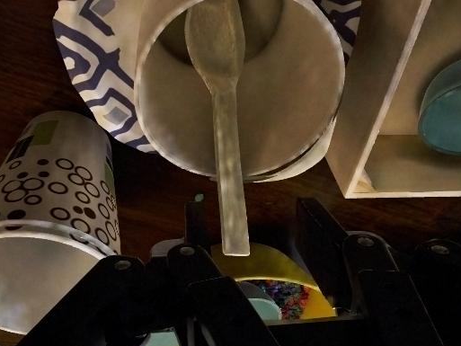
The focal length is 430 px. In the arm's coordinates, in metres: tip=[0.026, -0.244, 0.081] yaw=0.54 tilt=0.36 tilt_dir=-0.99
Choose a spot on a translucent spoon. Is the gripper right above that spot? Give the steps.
Translucent spoon: at (226, 38)
Where the gripper would land: (242, 192)
Gap right in the picture ~ 0.002 m
Gap up in the picture ~ 0.030 m
Picture right, in the arm's axes = (cos(yaw), sin(yaw)) = (cos(0.54), sin(0.54)) = (0.858, 0.514)
Picture up, in the arm's axes = (-sin(yaw), cos(yaw)) = (-0.514, 0.858)
Move = gap right * picture right + gap up * picture up = 0.002 * (0.858, 0.514) + 0.030 * (-0.514, 0.858) = (-0.014, 0.027) m
New position = tip + move = (0.026, -0.244) + (-0.014, 0.027) = (0.012, -0.217) m
Distance to move = sqrt((-0.014)**2 + 0.027**2) = 0.030 m
Lined up (within 0.02 m)? 0.030 >= 0.02, so no
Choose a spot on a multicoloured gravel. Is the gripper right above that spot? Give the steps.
Multicoloured gravel: at (293, 289)
Where the gripper would land: (242, 192)
Gap right in the picture ~ 0.074 m
Gap up in the picture ~ -0.195 m
Picture right, in the arm's axes = (cos(yaw), sin(yaw)) = (cos(0.54), sin(0.54)) = (0.858, 0.514)
Picture up, in the arm's axes = (-sin(yaw), cos(yaw)) = (-0.514, 0.858)
Move = gap right * picture right + gap up * picture up = 0.074 * (0.858, 0.514) + (-0.195) * (-0.514, 0.858) = (0.164, -0.129) m
New position = tip + move = (0.026, -0.244) + (0.164, -0.129) = (0.190, -0.373) m
Distance to move = sqrt(0.164**2 + (-0.129)**2) = 0.209 m
Lined up (within 0.02 m)? 0.209 >= 0.02, so no
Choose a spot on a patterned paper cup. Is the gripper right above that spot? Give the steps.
Patterned paper cup: at (48, 181)
Where the gripper would land: (242, 192)
Gap right in the picture ~ -0.091 m
Gap up in the picture ~ -0.018 m (measured parallel to the ground, though from here the point appears above the landing spot)
Picture right, in the arm's axes = (cos(yaw), sin(yaw)) = (cos(0.54), sin(0.54)) = (0.858, 0.514)
Picture up, in the arm's axes = (-sin(yaw), cos(yaw)) = (-0.514, 0.858)
Move = gap right * picture right + gap up * picture up = -0.091 * (0.858, 0.514) + (-0.018) * (-0.514, 0.858) = (-0.069, -0.062) m
New position = tip + move = (0.026, -0.244) + (-0.069, -0.062) = (-0.043, -0.306) m
Distance to move = sqrt((-0.069)**2 + (-0.062)**2) = 0.093 m
Lined up (within 0.02 m)? 0.093 >= 0.02, so no
